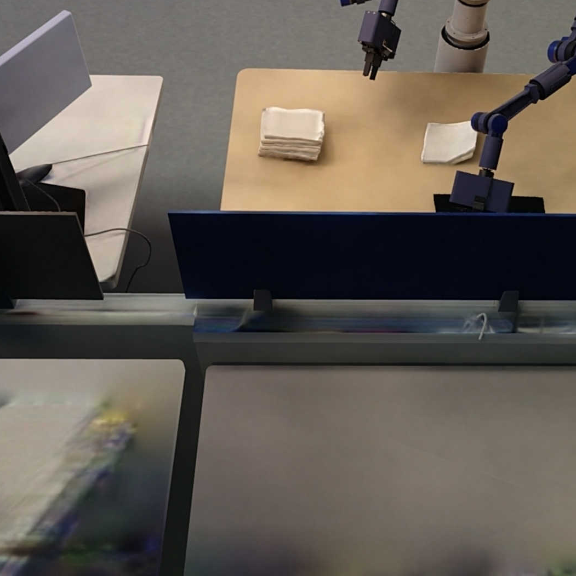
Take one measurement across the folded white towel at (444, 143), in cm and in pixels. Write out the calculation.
Actual size ≈ 15.3 cm
Edge pixels: (424, 144), (476, 142)
Apparent size = √((476 − 424)² + (144 − 142)²) = 52 px
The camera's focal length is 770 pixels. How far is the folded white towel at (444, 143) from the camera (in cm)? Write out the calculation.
Depth = focal length × actual size / apparent size = 770 × 15.3 / 52 = 226.6 cm
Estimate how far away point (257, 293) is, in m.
1.778
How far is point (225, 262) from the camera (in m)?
1.699
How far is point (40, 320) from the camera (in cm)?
179.1
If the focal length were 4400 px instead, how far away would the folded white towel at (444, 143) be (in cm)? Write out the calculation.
Depth = focal length × actual size / apparent size = 4400 × 15.3 / 52 = 1294.6 cm
